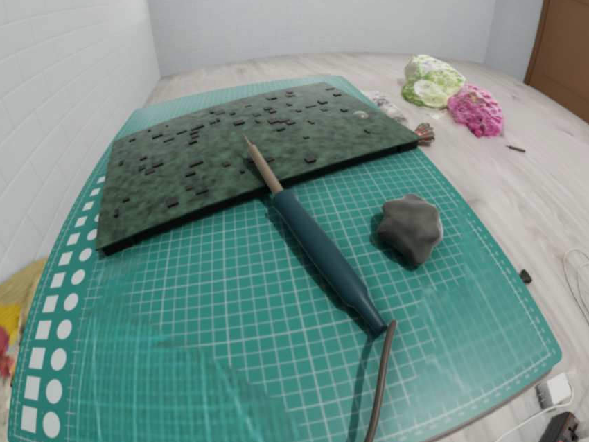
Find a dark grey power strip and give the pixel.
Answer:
[559, 422]

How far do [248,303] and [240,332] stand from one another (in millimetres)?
22

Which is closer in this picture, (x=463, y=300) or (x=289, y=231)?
(x=463, y=300)

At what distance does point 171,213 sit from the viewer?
0.24m

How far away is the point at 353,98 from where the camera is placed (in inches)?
15.73

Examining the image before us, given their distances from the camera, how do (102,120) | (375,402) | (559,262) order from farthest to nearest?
(102,120), (559,262), (375,402)

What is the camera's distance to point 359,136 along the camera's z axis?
0.31 m

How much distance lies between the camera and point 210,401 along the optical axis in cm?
14.0

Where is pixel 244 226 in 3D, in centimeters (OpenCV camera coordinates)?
(-4.3, 0.5, 24.1)

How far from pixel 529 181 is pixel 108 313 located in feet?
3.67

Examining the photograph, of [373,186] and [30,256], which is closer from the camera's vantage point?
[373,186]

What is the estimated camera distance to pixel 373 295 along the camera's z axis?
0.613 ft

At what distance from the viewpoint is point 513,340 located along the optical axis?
5.75 inches

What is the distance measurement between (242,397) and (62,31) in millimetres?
981

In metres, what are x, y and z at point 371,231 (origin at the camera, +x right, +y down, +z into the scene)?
(0.063, 0.009, 0.229)

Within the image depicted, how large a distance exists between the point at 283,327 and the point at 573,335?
2.117 feet

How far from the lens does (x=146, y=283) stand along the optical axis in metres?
0.20

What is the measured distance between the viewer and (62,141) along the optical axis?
0.56 m
